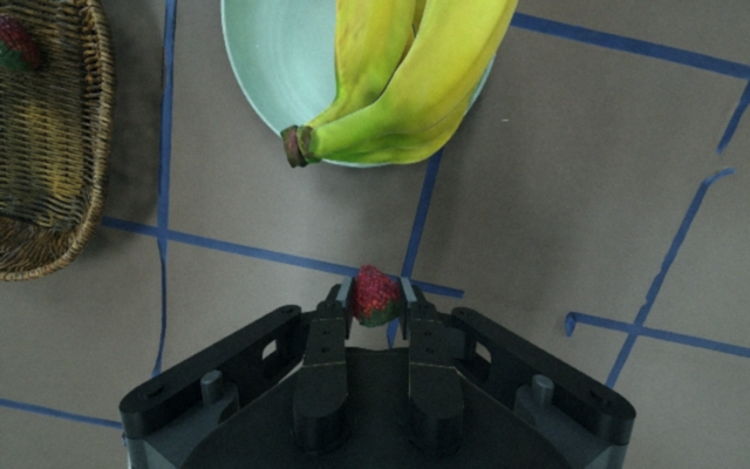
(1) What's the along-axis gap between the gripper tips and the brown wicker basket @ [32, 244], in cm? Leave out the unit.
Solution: 7.0
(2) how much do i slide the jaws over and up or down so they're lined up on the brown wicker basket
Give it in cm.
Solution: left 31.9, up 1.8
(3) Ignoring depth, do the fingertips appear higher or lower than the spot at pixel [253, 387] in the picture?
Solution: higher
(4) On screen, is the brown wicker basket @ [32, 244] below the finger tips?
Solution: no
